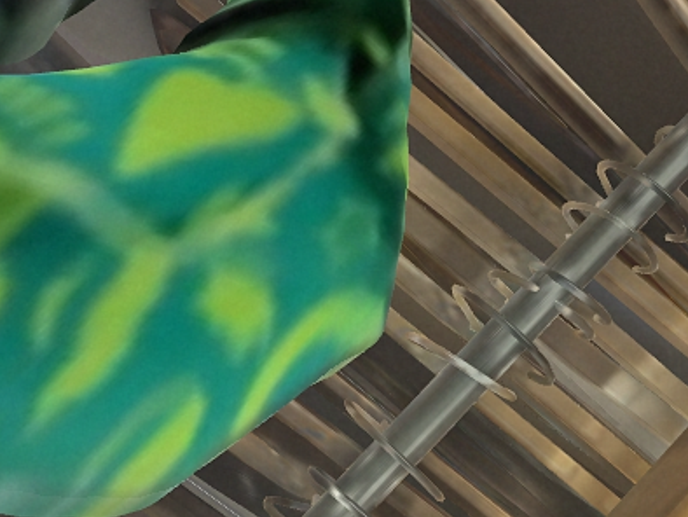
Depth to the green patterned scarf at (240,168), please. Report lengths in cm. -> 20 cm
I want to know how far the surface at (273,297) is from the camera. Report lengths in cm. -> 20 cm
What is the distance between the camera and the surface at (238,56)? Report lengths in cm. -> 21 cm
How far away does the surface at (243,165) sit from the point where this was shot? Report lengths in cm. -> 20 cm
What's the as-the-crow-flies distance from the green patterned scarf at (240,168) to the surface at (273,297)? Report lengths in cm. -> 3 cm
